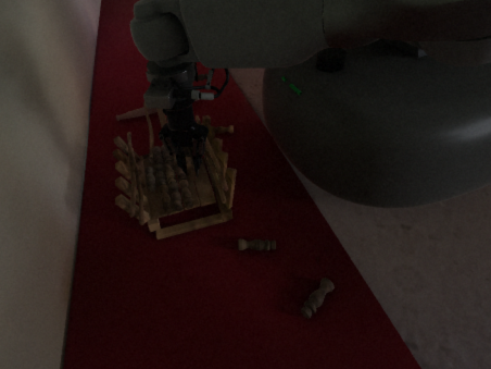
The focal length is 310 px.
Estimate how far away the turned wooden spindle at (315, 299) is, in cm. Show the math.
Actual size: about 7.8 cm
Opposite edges: (304, 315), (330, 280)
Apparent size = sqrt((330 - 304)^2 + (315 - 280)^2) = 44 px
Distance = focal length * actual size / apparent size = 310 * 7.8 / 44 = 55.0 cm
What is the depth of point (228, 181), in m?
0.665
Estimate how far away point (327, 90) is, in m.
0.621
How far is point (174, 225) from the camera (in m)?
0.711
